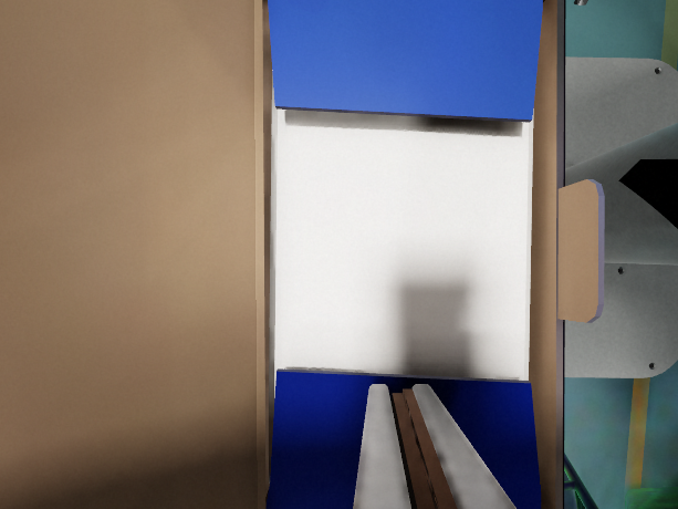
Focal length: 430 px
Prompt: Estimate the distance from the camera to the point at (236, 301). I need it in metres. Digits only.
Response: 0.092

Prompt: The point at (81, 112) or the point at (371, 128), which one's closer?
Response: point at (81, 112)

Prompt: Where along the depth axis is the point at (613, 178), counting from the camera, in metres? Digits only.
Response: 0.470

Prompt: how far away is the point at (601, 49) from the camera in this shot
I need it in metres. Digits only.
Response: 1.104

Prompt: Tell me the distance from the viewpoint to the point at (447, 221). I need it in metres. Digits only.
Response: 0.102

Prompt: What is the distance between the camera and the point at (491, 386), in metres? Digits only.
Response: 0.093

